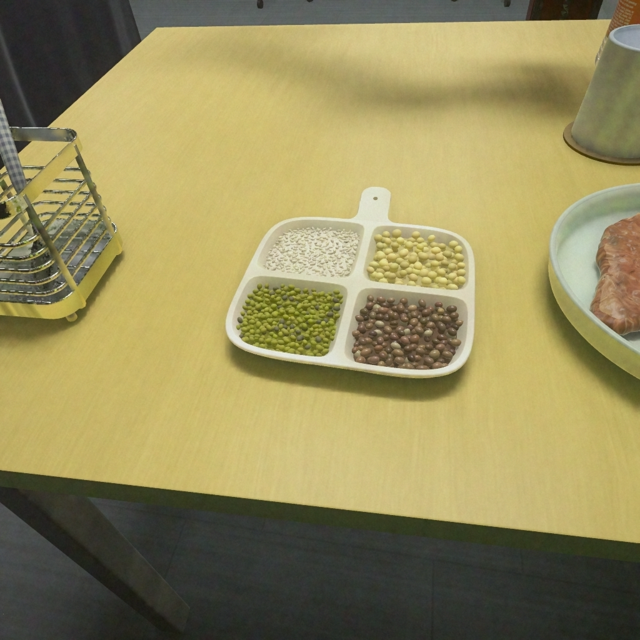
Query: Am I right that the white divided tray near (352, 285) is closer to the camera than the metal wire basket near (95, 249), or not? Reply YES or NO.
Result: YES
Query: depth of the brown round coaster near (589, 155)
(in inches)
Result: around 18.7 inches
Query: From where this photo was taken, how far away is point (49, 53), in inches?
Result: around 50.3 inches
